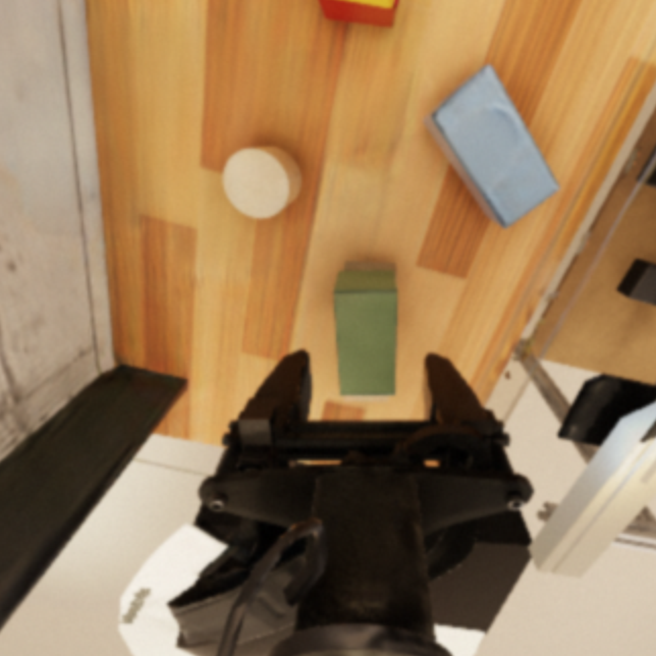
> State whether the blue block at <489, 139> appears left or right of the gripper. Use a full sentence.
Measured against the claw, the blue block at <489, 139> lies right.
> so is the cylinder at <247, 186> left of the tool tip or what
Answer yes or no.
Yes
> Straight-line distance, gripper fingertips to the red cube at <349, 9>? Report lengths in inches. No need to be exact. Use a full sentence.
Measured from the fingertips, the red cube at <349, 9> is 6 in away.
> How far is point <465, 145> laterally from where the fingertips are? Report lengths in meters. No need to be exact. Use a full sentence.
The lateral offset of point <465, 145> from the gripper fingertips is 0.04 m to the right.
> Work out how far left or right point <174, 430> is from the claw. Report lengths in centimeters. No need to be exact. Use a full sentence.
The lateral offset of point <174, 430> from the gripper fingertips is 14 cm to the left.
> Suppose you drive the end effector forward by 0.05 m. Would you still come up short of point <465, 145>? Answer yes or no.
No
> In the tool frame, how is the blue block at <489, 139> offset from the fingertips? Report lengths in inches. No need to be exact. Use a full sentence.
The fingertips will meet the blue block at <489, 139> after a gripper-frame move of 2 in to the right, 4 in up and 1 in forward.
